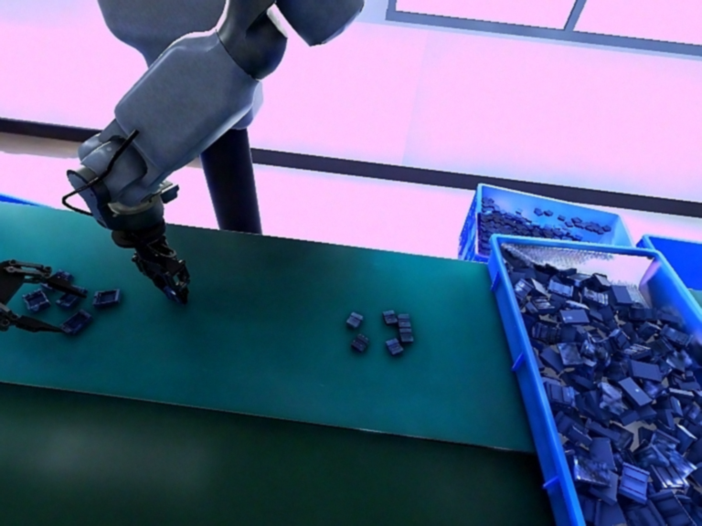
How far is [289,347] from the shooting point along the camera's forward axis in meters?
0.69

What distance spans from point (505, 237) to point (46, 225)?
107.7cm

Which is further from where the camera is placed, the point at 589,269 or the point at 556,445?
the point at 589,269

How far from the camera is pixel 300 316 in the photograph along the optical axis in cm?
73.4

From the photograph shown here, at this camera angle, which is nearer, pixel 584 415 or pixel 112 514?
pixel 112 514

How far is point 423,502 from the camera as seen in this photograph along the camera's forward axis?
21.25 inches

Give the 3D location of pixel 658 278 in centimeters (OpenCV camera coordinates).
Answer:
(68.7, 3.4, 80.4)

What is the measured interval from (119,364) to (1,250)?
444mm

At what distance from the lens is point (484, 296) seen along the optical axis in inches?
31.69

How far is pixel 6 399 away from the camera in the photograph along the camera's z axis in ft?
1.96

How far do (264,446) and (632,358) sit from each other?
67.4 cm

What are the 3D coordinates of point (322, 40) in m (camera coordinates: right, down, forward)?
(-0.031, -0.241, 0.390)

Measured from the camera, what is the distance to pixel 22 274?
58.6 centimetres

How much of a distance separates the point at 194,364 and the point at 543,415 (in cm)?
58.8

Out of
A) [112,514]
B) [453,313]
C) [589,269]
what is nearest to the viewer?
[112,514]

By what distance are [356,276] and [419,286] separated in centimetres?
14.4

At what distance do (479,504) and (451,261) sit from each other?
49.5cm

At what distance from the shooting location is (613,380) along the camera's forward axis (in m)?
0.65

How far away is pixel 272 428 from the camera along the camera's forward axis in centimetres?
59.5

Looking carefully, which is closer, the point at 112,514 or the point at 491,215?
the point at 112,514

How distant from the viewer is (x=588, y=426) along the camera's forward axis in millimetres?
584

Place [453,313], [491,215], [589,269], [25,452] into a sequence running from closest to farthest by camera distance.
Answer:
[25,452]
[453,313]
[589,269]
[491,215]

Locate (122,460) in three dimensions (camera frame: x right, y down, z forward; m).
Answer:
(-0.349, 0.301, 0.549)
